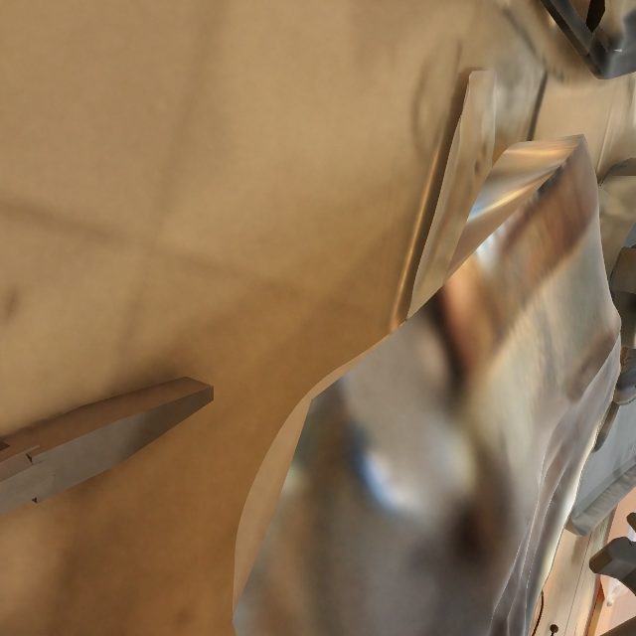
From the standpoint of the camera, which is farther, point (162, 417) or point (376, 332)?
point (376, 332)

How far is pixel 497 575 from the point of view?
0.301 feet

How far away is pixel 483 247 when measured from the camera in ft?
0.41

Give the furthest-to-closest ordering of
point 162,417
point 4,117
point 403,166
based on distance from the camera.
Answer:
point 403,166 → point 162,417 → point 4,117

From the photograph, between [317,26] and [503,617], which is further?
[317,26]

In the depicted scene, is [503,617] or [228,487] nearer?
[503,617]

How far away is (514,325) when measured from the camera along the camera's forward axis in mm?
125

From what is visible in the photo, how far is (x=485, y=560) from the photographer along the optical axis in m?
0.09

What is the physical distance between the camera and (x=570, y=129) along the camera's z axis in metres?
0.26

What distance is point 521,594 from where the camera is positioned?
0.11m

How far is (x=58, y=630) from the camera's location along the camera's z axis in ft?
0.32

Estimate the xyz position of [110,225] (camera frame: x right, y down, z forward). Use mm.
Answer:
(-28, -13, 91)

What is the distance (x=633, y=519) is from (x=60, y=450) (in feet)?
2.01

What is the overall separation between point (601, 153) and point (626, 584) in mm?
338

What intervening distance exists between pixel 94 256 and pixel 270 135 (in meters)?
0.04

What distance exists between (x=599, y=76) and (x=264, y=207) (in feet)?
0.56

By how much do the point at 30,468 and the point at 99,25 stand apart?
0.179ft

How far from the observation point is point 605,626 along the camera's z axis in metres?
0.73

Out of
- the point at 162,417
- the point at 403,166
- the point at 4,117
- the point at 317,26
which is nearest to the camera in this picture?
the point at 4,117

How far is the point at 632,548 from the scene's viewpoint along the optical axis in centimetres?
50.0

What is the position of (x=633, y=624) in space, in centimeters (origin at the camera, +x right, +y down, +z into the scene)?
(19.1, 18.6, 40.7)

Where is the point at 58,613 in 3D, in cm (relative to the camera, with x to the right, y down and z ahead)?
(-3.8, 4.3, 9.8)
